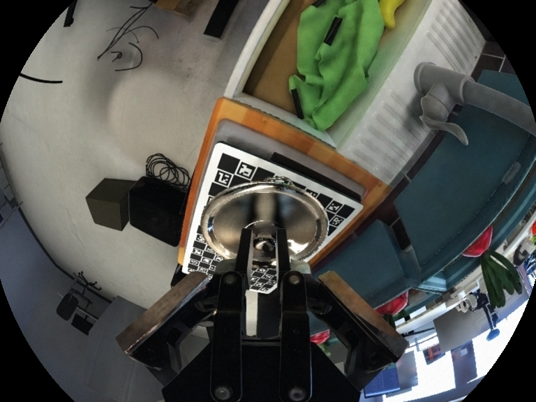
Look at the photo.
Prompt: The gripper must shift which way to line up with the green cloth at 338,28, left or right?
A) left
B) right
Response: B

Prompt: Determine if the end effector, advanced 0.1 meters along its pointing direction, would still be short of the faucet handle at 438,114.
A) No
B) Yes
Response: A

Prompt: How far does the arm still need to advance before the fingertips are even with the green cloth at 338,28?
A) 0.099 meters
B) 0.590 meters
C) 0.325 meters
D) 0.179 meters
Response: D

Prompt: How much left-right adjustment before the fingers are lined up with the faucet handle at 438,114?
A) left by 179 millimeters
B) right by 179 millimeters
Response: B

